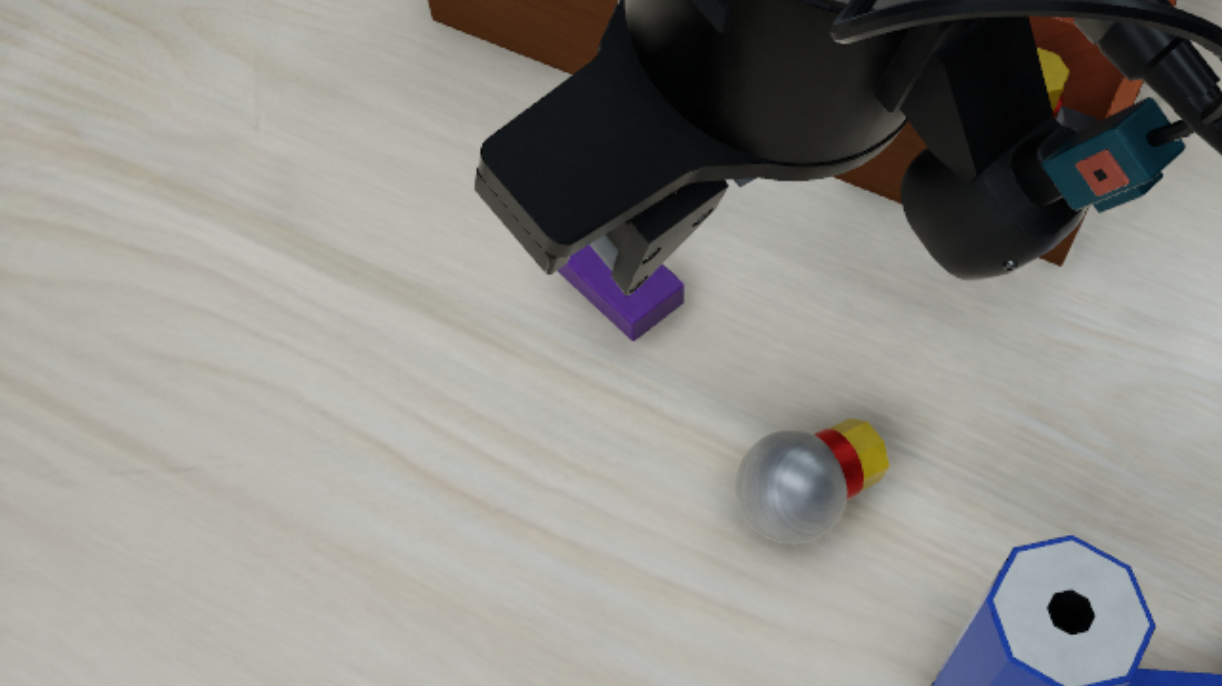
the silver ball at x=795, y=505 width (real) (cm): 3.9
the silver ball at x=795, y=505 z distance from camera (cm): 35.5
